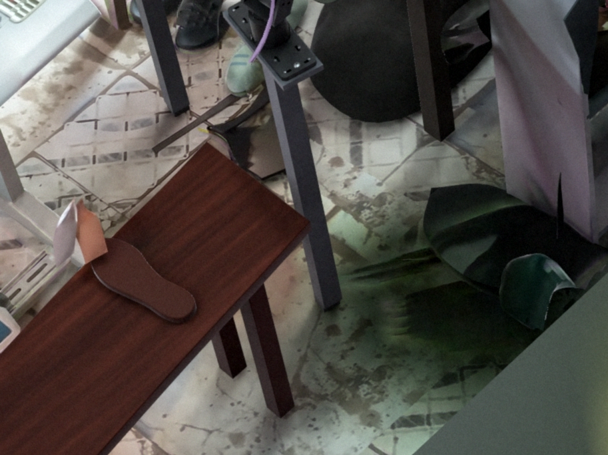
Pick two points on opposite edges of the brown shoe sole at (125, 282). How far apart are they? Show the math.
True span ~ 26.5 cm
Opposite edges: (58, 222), (168, 320)
Apparent span = sqrt((168 - 58)**2 + (320 - 222)**2) = 147 px
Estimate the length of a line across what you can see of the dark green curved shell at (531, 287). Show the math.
True span ~ 11.1 cm
Opposite edges: (505, 267), (549, 301)
Apparent span = sqrt((549 - 505)**2 + (301 - 267)**2) = 56 px
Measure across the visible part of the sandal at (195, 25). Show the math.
True span ~ 9.7 cm
Opposite edges: (176, 24), (218, 27)
Apparent span = sqrt((218 - 176)**2 + (27 - 24)**2) = 42 px
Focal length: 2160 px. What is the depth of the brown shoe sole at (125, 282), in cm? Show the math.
Distance = focal length * true span / apparent span = 2160 * 26.5 / 147 = 389.4 cm
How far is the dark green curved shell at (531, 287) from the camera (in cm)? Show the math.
Distance = focal length * true span / apparent span = 2160 * 11.1 / 56 = 428.1 cm
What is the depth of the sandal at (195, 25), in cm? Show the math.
Distance = focal length * true span / apparent span = 2160 * 9.7 / 42 = 498.9 cm
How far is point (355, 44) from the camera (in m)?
4.593
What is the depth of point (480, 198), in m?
4.383
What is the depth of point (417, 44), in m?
4.338
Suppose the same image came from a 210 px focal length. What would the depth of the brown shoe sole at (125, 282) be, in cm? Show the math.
Distance = focal length * true span / apparent span = 210 * 26.5 / 147 = 37.9 cm
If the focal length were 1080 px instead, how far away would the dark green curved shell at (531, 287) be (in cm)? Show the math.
Distance = focal length * true span / apparent span = 1080 * 11.1 / 56 = 214.1 cm
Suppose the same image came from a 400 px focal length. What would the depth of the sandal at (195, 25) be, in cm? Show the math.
Distance = focal length * true span / apparent span = 400 * 9.7 / 42 = 92.4 cm
